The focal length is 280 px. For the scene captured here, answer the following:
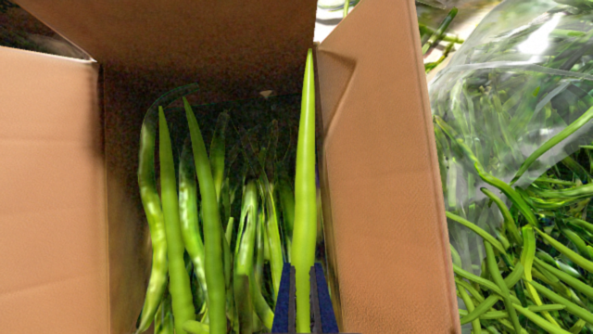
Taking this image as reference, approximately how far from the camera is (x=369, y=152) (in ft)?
0.579

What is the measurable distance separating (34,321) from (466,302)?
438 mm

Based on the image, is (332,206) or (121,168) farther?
(121,168)

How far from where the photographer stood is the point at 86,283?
0.208 m

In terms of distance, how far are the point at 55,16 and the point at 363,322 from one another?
277 mm

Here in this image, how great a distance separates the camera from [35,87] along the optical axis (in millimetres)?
203

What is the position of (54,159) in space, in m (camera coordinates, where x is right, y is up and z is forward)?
(-0.176, 0.006, 0.205)

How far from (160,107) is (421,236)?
0.230 metres

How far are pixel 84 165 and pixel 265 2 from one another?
18.0 cm

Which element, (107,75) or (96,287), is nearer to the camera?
(96,287)

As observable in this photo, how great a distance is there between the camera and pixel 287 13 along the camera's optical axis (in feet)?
0.611

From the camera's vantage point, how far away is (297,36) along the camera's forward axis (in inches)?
8.46

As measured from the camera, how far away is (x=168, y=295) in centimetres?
24.3

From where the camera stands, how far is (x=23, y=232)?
0.189 m

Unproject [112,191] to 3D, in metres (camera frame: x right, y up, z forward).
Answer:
(-0.150, -0.020, 0.230)

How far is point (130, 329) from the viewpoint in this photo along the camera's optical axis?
23.7 cm
